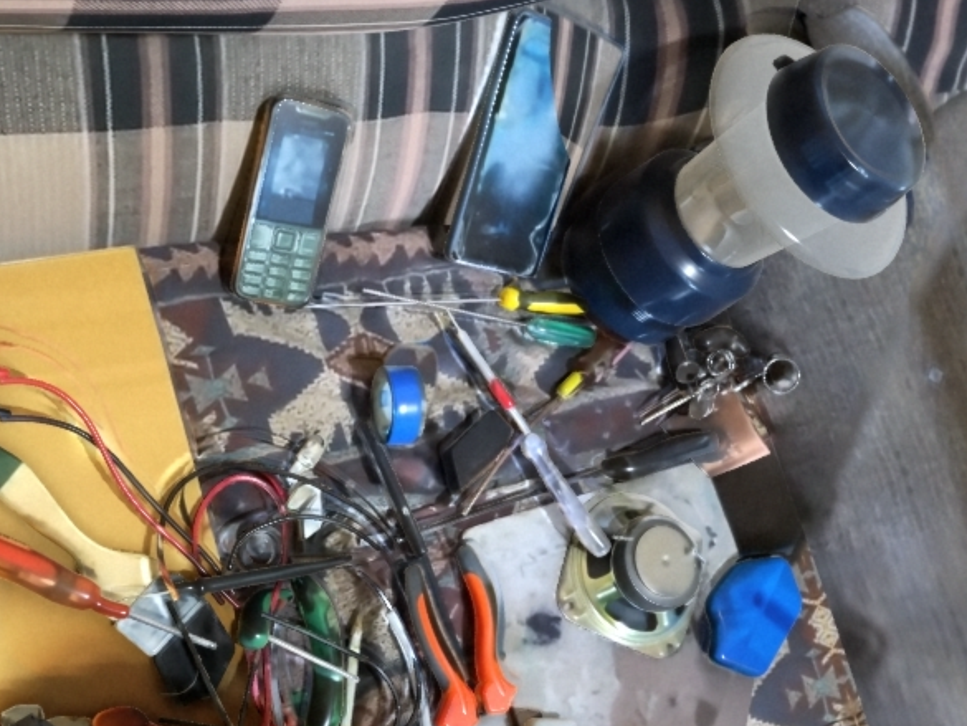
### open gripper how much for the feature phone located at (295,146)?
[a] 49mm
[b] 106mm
[a]

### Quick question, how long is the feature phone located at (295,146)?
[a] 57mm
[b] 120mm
[b]

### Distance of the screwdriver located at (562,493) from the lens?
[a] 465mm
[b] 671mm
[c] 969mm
[b]

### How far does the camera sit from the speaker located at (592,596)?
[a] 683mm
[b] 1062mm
[a]

